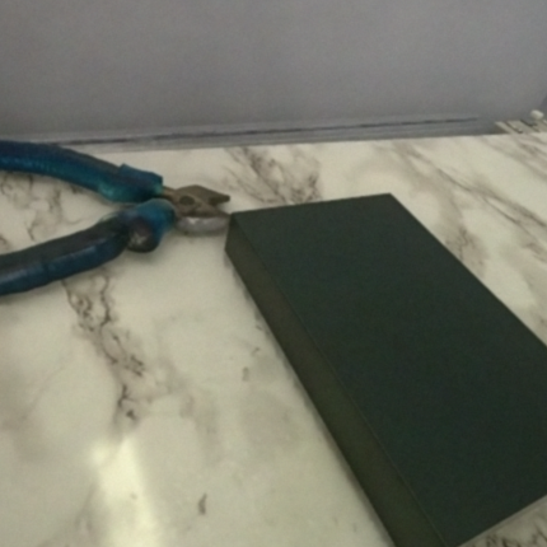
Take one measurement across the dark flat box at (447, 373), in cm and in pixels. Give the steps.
Actual span ≈ 16.0 cm
Opposite edges: (344, 198), (529, 511)
Span in the image = sqrt((529 - 344)^2 + (511 - 198)^2) = 364 px
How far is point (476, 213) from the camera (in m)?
0.339
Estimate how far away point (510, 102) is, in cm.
53.1
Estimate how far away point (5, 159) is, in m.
0.260
